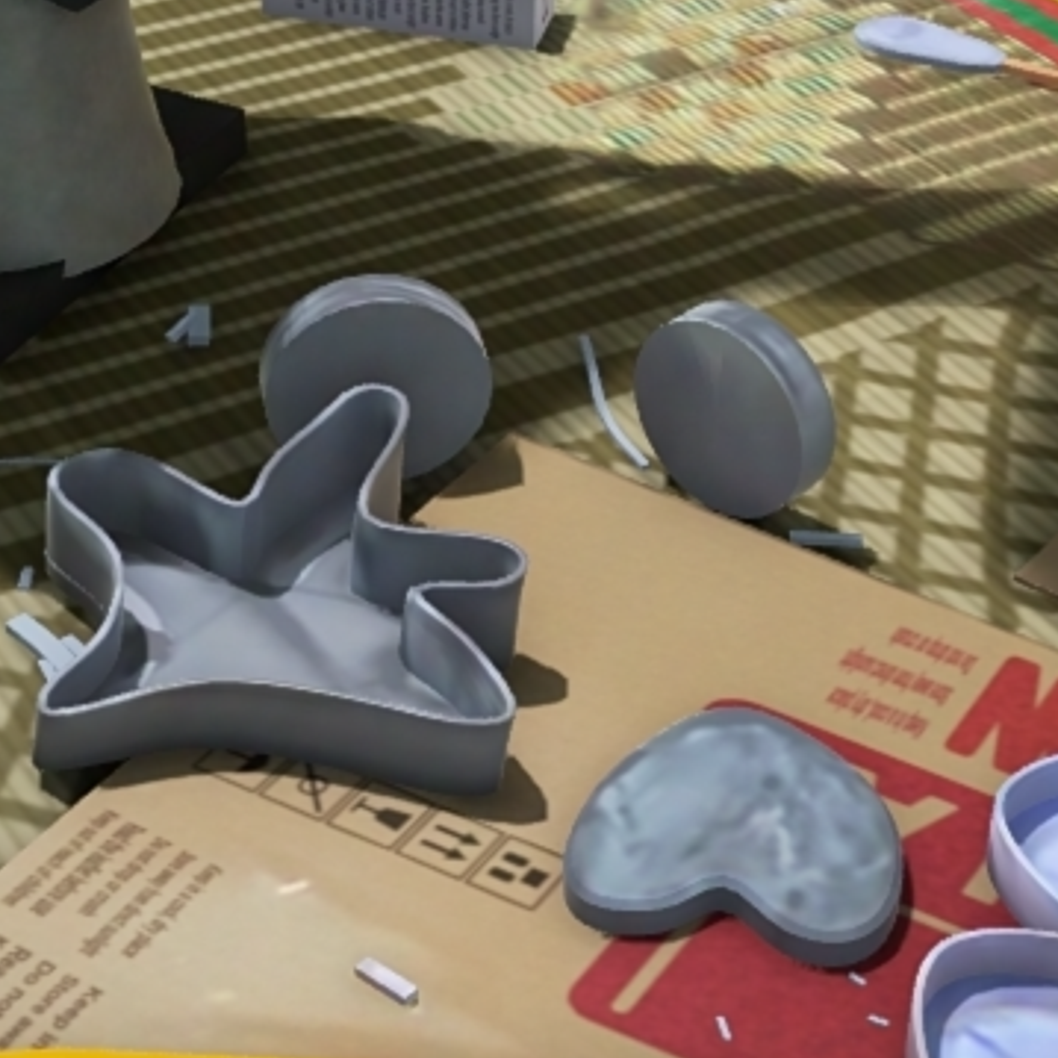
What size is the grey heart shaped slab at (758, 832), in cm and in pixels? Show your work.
Actual size ≈ 8.5 cm
Edge pixels: (583, 805), (901, 855)
Size in the image = √((901 − 583)² + (855 − 805)²) = 322 px
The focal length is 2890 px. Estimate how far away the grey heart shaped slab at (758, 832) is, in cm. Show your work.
Depth = focal length × actual size / size in the image = 2890 × 8.5 / 322 = 76.3 cm
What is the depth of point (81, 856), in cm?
76.1
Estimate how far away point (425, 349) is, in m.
0.877
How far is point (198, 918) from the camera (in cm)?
74.5
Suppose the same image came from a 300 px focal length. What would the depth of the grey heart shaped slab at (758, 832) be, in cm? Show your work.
Depth = focal length × actual size / size in the image = 300 × 8.5 / 322 = 7.9 cm
